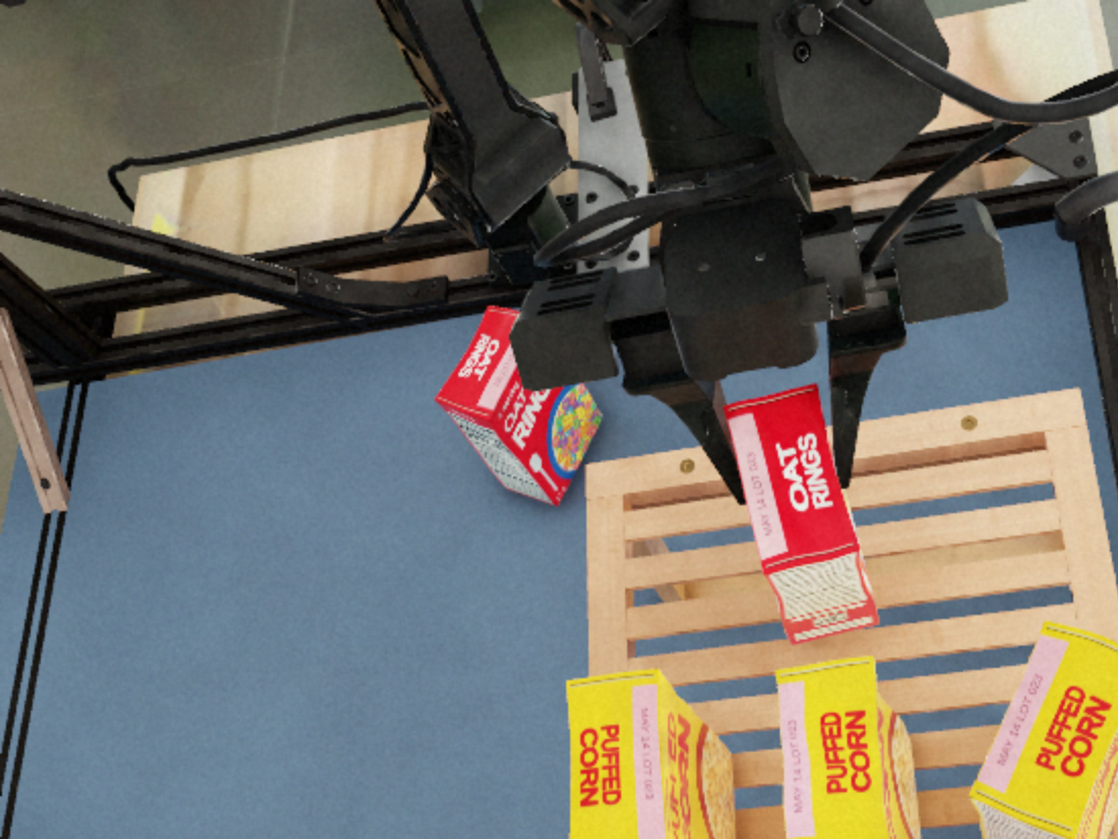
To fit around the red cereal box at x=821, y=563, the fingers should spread 4 cm.
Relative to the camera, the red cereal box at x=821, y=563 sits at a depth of 57 cm.
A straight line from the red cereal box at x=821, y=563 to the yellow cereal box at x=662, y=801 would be 11 cm long.
